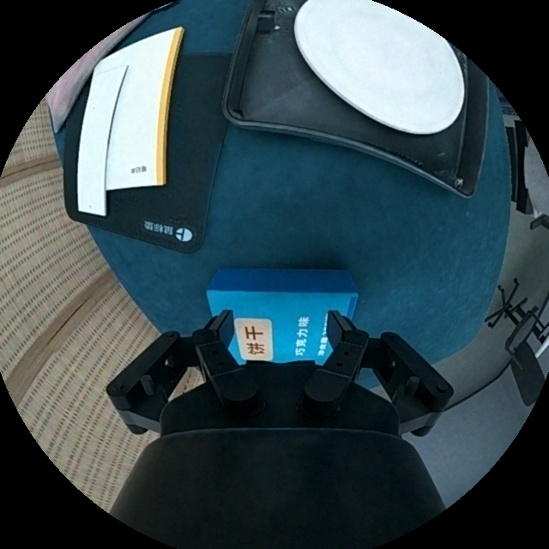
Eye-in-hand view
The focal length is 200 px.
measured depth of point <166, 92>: 12.9 cm
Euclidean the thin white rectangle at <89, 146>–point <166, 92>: 13.6 cm
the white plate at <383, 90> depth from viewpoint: 12.3 cm
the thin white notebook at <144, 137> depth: 15.5 cm
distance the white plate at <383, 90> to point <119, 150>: 30.7 cm
